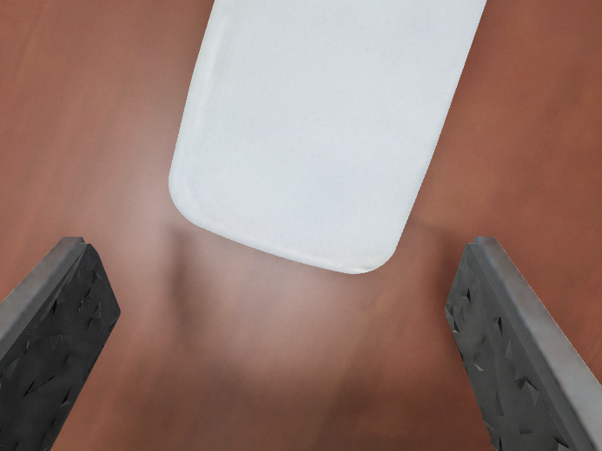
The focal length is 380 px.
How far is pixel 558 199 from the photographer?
0.121 meters

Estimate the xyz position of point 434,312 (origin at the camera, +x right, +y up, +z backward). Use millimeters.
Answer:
(44, -29, -124)

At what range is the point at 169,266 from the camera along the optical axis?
0.412 feet

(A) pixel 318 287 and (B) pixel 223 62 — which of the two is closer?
(B) pixel 223 62

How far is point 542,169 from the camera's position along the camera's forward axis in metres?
0.121

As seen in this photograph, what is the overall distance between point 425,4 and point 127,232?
106 millimetres

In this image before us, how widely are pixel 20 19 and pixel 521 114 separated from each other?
0.161 meters

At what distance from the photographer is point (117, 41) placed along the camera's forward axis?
0.122 metres

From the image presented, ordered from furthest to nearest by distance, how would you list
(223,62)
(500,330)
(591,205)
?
1. (591,205)
2. (223,62)
3. (500,330)

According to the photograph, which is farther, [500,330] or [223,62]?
[223,62]

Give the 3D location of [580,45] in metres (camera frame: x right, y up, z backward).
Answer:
(0.088, 0.057, -0.119)

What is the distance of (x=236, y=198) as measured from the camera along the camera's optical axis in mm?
89

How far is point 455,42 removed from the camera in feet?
0.275

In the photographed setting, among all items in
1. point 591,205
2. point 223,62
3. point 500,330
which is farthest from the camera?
point 591,205

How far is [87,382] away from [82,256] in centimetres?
7.4

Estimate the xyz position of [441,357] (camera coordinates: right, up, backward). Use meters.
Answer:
(0.047, -0.044, -0.125)

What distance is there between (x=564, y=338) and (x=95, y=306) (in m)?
0.088

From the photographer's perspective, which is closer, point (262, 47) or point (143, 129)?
point (262, 47)

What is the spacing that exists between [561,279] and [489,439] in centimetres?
5.9

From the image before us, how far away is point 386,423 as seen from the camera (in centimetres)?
12.7

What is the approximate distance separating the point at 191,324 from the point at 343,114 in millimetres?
84

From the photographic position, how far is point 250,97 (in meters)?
0.084

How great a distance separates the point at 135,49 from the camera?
0.122 m
